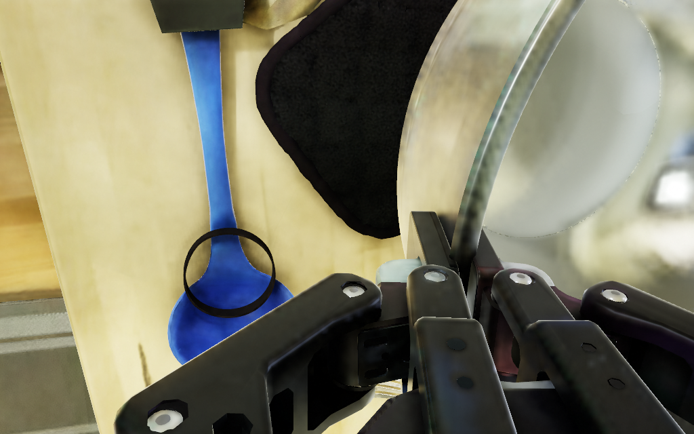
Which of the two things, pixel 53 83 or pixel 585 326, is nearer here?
pixel 585 326

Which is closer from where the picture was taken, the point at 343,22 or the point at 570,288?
the point at 570,288

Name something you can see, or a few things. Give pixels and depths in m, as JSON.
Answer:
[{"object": "black ring", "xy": [216, 313], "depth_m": 0.388}]

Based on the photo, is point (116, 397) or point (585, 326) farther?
point (116, 397)

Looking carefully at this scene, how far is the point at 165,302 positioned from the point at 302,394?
32.6 centimetres

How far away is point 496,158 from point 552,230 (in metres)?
0.21

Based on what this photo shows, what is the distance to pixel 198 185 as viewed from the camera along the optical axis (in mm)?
385

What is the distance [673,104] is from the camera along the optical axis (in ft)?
1.02

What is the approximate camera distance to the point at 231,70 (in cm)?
36.3

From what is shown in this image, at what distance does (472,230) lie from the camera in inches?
5.37

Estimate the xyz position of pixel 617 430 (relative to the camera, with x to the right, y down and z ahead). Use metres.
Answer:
(0.037, 0.029, 0.080)

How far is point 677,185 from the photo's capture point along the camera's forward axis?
1.048 feet

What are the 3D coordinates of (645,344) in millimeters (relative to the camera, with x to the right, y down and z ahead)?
(64, 27, 125)

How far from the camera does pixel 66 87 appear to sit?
341mm

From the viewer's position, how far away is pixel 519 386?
0.324 ft

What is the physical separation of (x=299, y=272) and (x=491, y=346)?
1.011 ft

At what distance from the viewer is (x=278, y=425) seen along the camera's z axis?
0.11 metres
